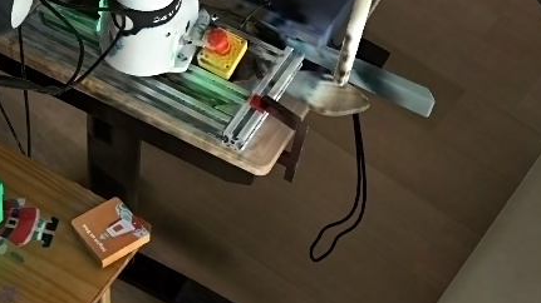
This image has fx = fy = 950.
breadth of the tiny board book seen at column 121, row 227	0.07 meters
